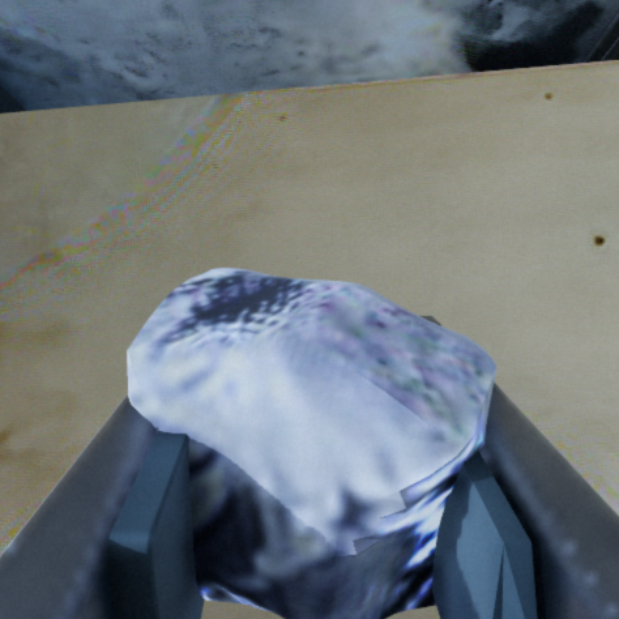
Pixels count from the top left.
So is the paper ball at pixel [337, 414] further from the camera than 9.9 centimeters, would you say?
(A) No (B) Yes
(A)
So is the spot at pixel [166, 301] further from the camera than 10 centimeters, would you say?
(A) Yes (B) No
(B)
So is the spot at pixel [161, 408] further from the camera than 2.1 centimeters, would you say?
(A) No (B) Yes
(B)
So is the spot at pixel [344, 539] further from the camera than 3 centimeters, would you say?
(A) Yes (B) No
(A)
So is the spot at pixel [297, 375] further from the camera than 3 centimeters, would you say?
(A) No (B) Yes
(B)
So is the spot at pixel [566, 500] further from the camera than 8.7 centimeters, would you say?
(A) No (B) Yes
(A)
Using depth, how far is the spot at pixel [344, 539] from the paper ball at pixel [337, 414]? A rough figure will do.
1 centimeter
